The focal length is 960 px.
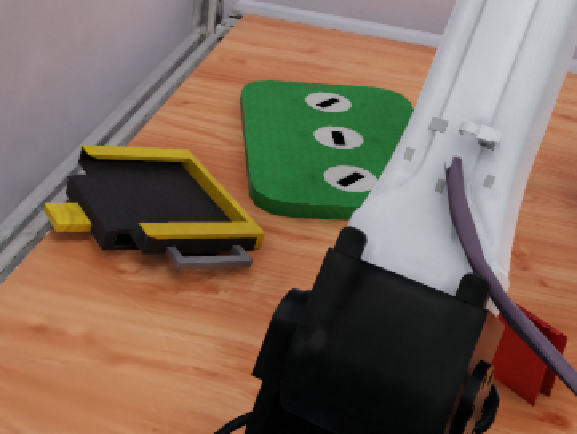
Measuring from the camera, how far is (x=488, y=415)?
0.383 meters

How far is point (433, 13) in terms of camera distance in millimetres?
1099

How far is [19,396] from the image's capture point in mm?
526

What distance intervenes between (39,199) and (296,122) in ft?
0.742

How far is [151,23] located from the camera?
0.998m

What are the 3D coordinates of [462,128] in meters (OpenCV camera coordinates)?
(0.066, -0.034, 0.363)

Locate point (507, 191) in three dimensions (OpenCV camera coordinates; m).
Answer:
(0.084, -0.010, 0.367)

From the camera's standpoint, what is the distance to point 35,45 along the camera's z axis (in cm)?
74.3

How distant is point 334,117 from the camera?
0.848 meters

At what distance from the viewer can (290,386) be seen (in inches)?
14.82

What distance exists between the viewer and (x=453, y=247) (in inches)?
14.30

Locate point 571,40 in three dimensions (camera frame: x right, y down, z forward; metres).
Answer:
(0.116, -0.072, 0.388)

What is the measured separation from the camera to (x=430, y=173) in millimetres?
371
